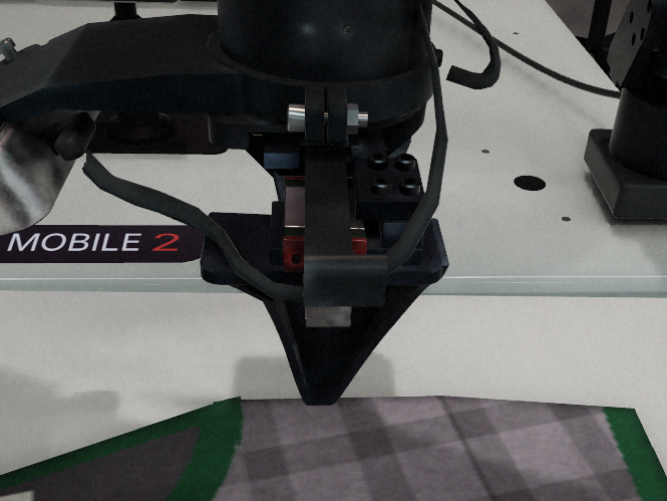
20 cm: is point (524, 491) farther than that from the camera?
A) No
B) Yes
B
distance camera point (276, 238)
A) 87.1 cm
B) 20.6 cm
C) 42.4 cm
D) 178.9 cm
B
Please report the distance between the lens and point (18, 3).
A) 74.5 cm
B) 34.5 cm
A
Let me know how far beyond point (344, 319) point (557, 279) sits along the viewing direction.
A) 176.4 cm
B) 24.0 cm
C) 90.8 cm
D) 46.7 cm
B
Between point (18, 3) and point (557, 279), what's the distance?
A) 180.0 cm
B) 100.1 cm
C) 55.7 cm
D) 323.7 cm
C
